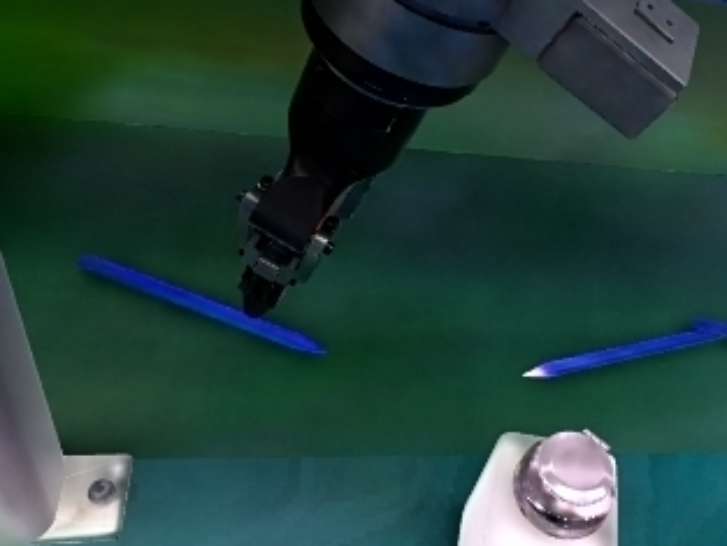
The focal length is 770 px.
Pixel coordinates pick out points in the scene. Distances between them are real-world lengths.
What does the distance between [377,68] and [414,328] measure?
241mm

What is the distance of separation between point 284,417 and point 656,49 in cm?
27.5

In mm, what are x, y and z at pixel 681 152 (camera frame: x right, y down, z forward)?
(270, -102, 616)

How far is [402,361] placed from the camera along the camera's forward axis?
0.450m

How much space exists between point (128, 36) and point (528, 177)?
1.074 ft

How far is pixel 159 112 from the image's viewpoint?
1.871ft

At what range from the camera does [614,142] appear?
0.613 m

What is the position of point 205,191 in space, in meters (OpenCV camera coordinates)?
(-0.099, -0.053, 0.524)

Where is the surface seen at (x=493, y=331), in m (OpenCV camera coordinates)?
(0.082, 0.036, 0.471)

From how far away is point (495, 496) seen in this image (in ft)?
1.018

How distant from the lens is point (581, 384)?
451mm

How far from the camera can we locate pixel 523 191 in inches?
22.07

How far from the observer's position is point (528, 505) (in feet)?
0.968

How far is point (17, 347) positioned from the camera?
11.98 inches

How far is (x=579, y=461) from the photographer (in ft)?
0.958
